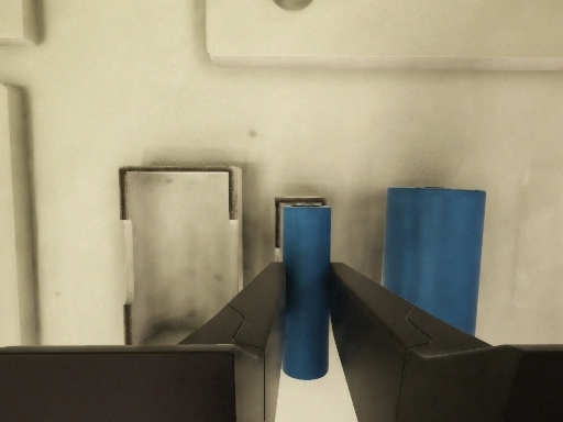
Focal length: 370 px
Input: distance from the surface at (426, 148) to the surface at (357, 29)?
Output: 0.053 m.
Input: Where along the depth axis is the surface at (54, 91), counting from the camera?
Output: 0.140 m.
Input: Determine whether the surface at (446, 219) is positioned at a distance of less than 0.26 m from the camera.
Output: Yes.
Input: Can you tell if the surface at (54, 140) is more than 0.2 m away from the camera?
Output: No.
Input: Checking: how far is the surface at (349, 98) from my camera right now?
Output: 0.143 m.
